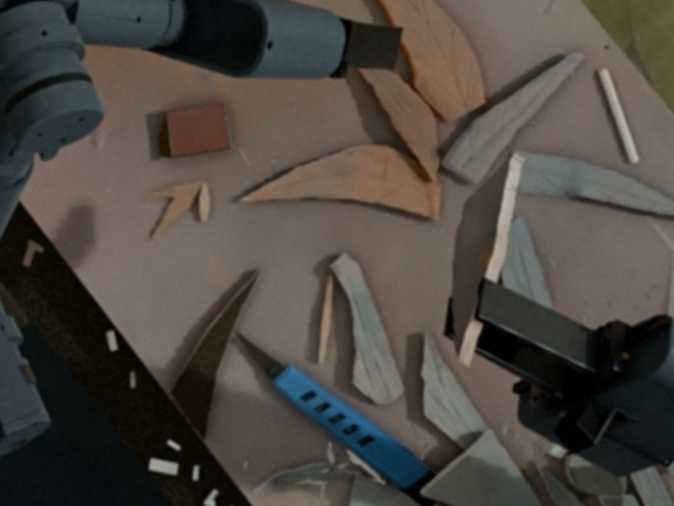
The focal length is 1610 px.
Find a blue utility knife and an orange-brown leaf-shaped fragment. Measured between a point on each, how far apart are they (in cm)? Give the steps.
Blue utility knife: at (302, 389), depth: about 133.4 cm
Orange-brown leaf-shaped fragment: at (451, 94), depth: about 133.6 cm
Offset across the image: about 27.3 cm
Depth offset = 133.6 - 133.4 = 0.2 cm
Total distance = sqrt(offset across the image^2 + depth offset^2) = sqrt(27.3^2 + 0.2^2) = 27.3 cm
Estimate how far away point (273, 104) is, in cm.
136.0
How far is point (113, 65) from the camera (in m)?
1.376
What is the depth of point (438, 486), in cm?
130.4
